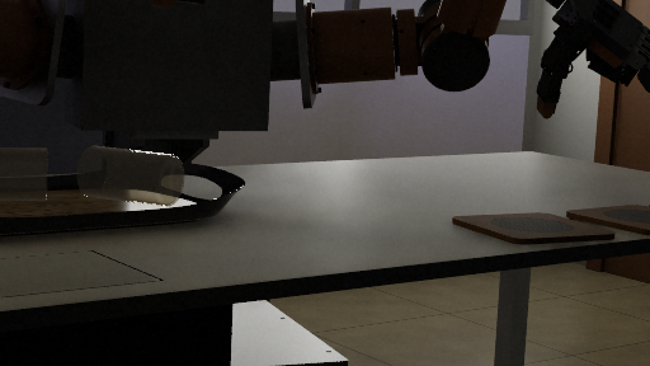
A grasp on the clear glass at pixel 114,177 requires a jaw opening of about 6 centimeters.
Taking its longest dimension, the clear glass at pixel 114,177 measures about 13 centimeters.
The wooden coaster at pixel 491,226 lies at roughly 156 centimeters from the camera.
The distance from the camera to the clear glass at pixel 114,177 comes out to 159 centimeters.
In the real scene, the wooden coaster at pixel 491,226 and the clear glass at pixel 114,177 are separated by 46 centimeters, point to point.
